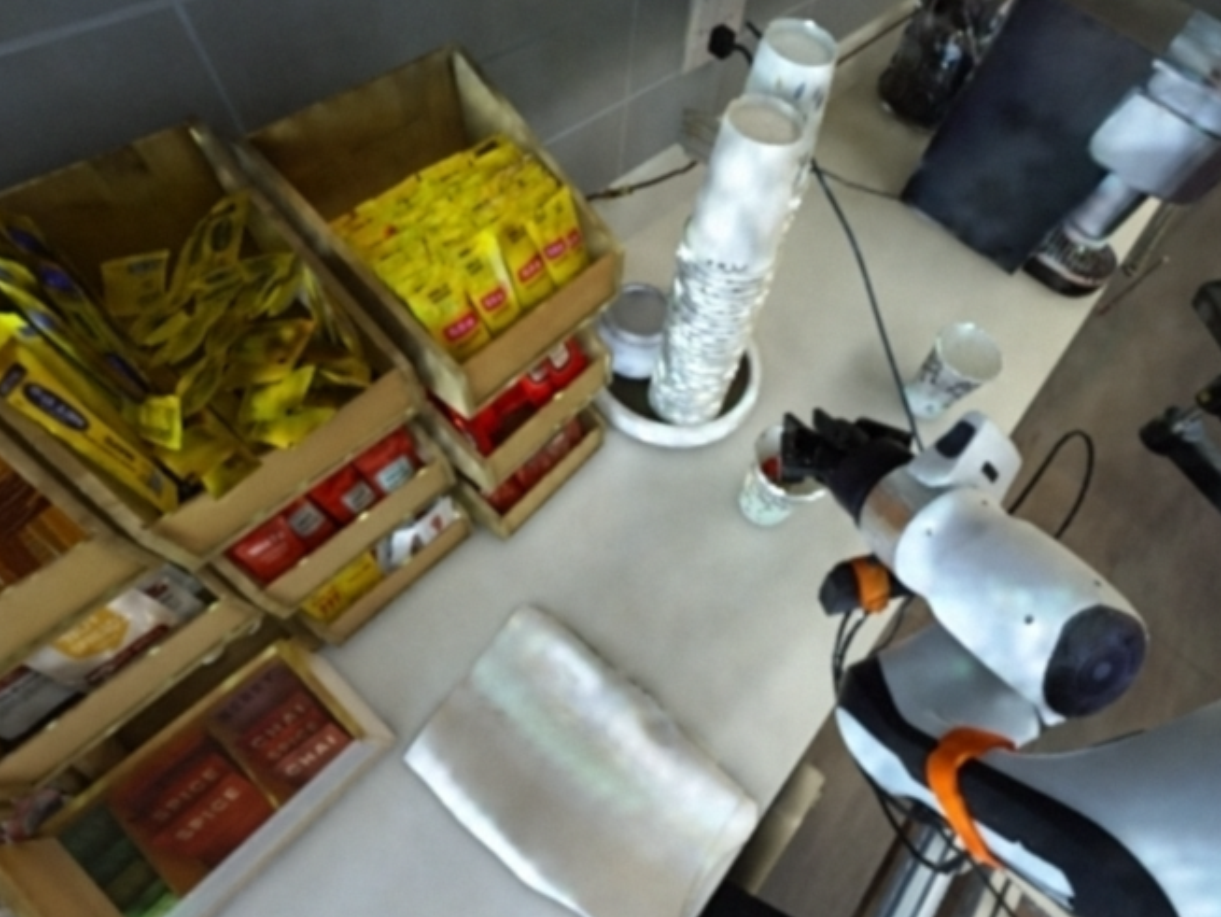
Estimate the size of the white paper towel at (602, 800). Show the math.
Real span ≈ 28.8 cm
Edge pixels: (463, 680), (699, 884)
Span in pixels = √((699 - 463)² + (884 - 680)²) = 312 px
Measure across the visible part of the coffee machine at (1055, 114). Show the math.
Real span ≈ 35.2 cm
Edge pixels: (972, 66), (1202, 198)
Span in pixels = √((1202 - 972)² + (198 - 66)²) = 265 px
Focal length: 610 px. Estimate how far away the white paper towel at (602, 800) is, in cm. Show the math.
Distance from the camera = focal length × real span / span in pixels = 610 × 28.8 / 312 = 56.3 cm
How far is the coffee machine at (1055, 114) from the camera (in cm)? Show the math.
Distance from the camera = focal length × real span / span in pixels = 610 × 35.2 / 265 = 81.0 cm
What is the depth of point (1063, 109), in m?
0.809
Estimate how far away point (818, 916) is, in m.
1.299
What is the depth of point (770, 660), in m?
0.652
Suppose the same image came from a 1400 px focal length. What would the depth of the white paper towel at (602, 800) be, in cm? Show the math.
Distance from the camera = focal length × real span / span in pixels = 1400 × 28.8 / 312 = 129.2 cm
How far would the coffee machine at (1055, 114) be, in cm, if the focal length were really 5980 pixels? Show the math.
Distance from the camera = focal length × real span / span in pixels = 5980 × 35.2 / 265 = 794.3 cm
